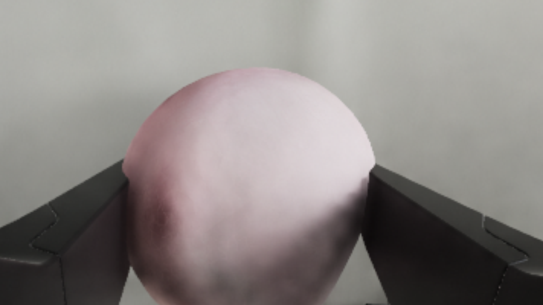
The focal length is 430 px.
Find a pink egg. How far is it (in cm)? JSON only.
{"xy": [218, 205], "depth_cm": 8.2}
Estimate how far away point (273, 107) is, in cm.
9.1
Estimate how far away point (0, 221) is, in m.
0.161
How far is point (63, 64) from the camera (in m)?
0.175
